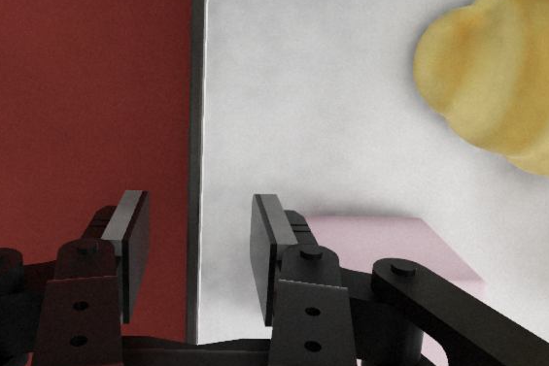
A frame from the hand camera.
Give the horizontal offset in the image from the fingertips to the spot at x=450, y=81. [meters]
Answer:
0.081 meters right
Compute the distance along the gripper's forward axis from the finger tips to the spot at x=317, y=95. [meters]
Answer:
0.047 meters
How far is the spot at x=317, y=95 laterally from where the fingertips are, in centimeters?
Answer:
4.3 centimeters right
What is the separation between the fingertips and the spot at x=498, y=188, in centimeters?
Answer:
12.5 centimeters
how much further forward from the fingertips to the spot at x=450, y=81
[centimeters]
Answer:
2.6 centimeters
